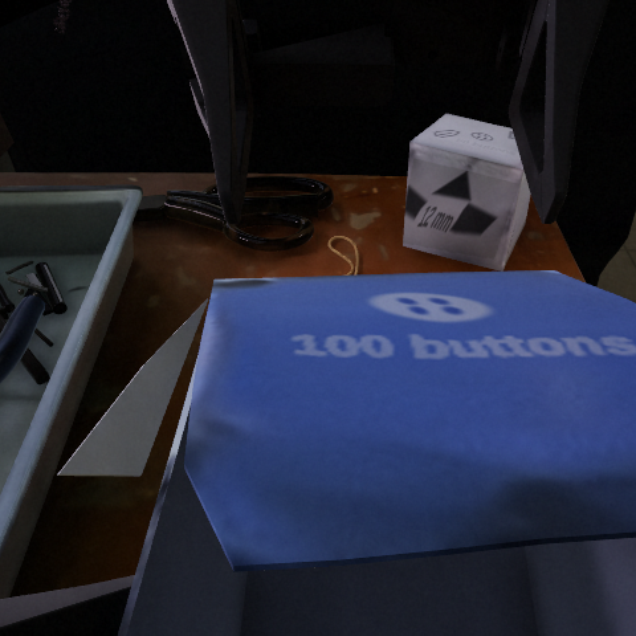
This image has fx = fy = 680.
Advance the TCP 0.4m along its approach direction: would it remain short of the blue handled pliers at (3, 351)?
Nope.

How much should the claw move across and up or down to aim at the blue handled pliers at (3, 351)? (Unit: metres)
0.179m to the left, 0.012m up.

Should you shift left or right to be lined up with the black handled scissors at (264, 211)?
Left.

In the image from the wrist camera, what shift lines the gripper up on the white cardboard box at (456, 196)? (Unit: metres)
0.049m to the right, 0.092m up.

